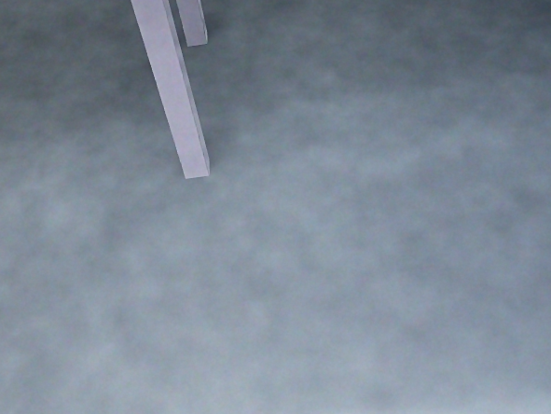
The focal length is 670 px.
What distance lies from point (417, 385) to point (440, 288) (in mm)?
153

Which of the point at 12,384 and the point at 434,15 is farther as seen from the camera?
the point at 434,15

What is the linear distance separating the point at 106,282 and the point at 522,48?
2.836 feet

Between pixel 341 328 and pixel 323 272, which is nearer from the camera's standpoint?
pixel 341 328

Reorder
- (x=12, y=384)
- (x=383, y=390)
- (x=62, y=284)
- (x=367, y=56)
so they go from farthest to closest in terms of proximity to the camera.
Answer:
1. (x=367, y=56)
2. (x=62, y=284)
3. (x=12, y=384)
4. (x=383, y=390)

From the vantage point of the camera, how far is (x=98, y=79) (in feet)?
4.43

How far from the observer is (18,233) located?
3.636 ft

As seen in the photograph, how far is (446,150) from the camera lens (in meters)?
1.13

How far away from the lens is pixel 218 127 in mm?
1222

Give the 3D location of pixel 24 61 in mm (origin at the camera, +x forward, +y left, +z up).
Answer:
(1421, 535, 311)

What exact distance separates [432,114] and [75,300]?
673 millimetres

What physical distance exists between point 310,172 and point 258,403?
0.41 metres

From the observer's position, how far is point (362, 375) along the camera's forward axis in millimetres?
887

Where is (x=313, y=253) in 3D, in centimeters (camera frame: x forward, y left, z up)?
(102.0, -5.8, -7.0)

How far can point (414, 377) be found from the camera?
2.880 feet

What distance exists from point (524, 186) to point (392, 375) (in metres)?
0.39

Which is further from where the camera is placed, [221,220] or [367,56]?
[367,56]

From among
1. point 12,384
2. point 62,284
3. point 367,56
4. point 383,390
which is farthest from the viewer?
point 367,56

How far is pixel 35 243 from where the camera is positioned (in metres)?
1.09

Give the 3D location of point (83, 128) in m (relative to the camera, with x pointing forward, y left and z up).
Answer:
(1.261, 0.363, 0.149)

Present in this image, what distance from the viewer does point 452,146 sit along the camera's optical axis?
113.0 centimetres

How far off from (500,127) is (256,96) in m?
0.43

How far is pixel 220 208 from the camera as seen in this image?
3.600 feet
